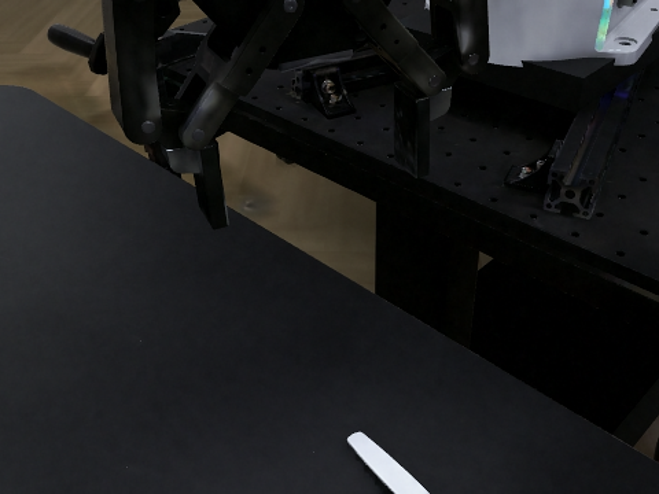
### What's the camera's distance to the spot at <391, 224>, in millimetres? Just the number.
670

### Who is nearer to the camera, the spot at <13, 493> or the spot at <144, 343>?
spot at <13, 493>

### The spot at <577, 316> is how far from the camera, in millimetres? Just the number.
1319

### Need to know how much deeper the spot at <284, 231> is than the spot at <496, 43>. [millimetres] Just the number.
1312

### Could you estimate how far the spot at <29, 324> is from the camera, in millimetres? Just the number.
479

### Using depth, how far is the spot at <144, 343> from the spot at <577, 316>, in millimetres? Just the number.
1010

